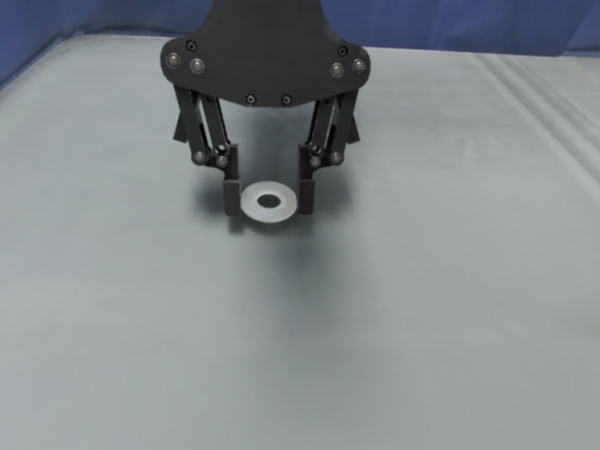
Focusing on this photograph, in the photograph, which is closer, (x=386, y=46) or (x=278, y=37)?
(x=278, y=37)

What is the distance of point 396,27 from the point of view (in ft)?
1.515

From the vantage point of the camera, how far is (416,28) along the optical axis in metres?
0.462

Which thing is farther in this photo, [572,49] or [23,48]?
[572,49]

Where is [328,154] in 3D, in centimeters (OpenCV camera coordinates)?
(1.4, -3.4, 21.2)

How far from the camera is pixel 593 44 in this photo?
0.473m

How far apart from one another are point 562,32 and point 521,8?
57mm

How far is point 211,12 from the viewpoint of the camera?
184 millimetres

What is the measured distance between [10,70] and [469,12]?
42.0 centimetres

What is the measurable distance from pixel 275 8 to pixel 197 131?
0.204 feet

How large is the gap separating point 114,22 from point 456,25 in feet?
1.123

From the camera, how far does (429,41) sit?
471 mm

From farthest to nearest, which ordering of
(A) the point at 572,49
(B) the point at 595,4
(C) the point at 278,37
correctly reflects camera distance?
1. (A) the point at 572,49
2. (B) the point at 595,4
3. (C) the point at 278,37

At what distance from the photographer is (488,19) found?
0.456 metres

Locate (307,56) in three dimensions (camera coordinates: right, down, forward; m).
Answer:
(0.003, -0.073, 0.192)

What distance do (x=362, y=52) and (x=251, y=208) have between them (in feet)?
0.294

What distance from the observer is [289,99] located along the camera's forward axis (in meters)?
0.197

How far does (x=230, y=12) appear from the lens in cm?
18.4

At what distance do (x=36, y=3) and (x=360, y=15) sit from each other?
290mm

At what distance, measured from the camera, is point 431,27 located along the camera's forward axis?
462 mm

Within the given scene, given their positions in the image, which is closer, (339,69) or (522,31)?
(339,69)

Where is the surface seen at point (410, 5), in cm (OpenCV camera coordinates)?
(11.3, -22.4, 44.8)

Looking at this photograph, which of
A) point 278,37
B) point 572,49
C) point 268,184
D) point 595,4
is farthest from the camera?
point 572,49
